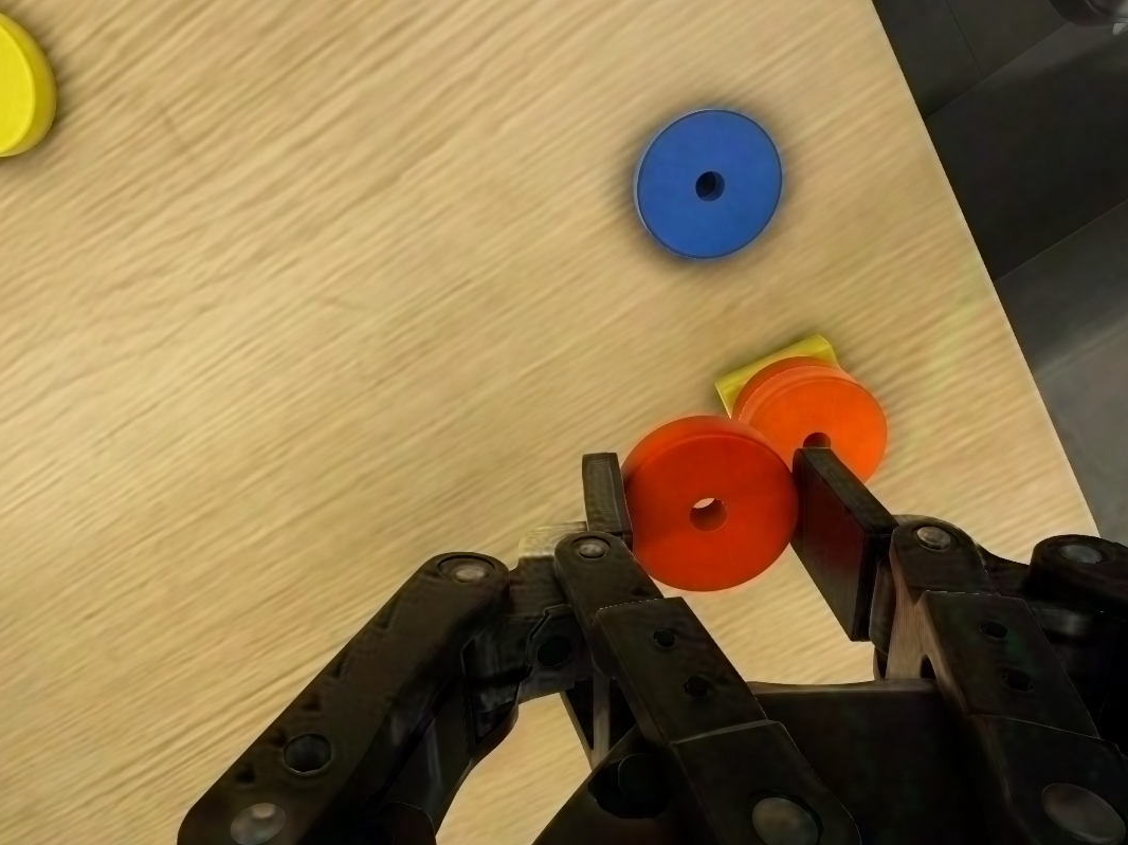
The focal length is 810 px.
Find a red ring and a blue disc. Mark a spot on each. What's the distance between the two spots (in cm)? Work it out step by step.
Red ring: at (708, 454), depth ≈ 15.7 cm
Blue disc: at (749, 193), depth ≈ 20.6 cm
Gap across the image ≈ 6.8 cm
Depth gap = 20.6 − 15.7 = 4.9 cm
Straight-line distance = √(gap across the image² + depth gap²) = √(6.8² + 4.9²) = 8.4 cm
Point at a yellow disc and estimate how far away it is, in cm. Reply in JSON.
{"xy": [22, 98], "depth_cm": 20.0}
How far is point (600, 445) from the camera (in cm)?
24.4
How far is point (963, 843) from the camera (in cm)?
7.4
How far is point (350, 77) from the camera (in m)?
0.207
